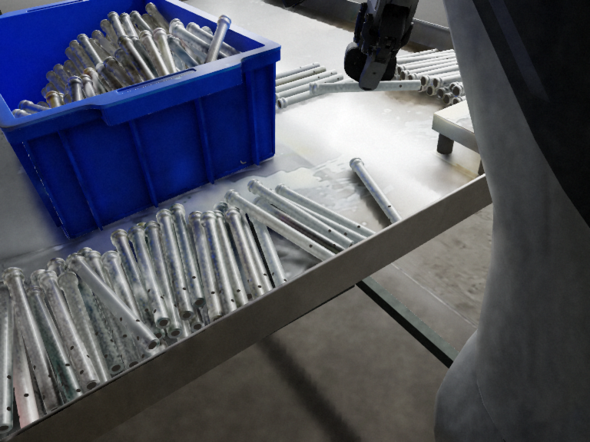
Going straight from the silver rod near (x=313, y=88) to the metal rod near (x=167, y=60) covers 163mm.
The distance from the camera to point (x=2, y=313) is 368mm.
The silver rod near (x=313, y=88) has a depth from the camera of 553mm.
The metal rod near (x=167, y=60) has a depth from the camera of 513mm.
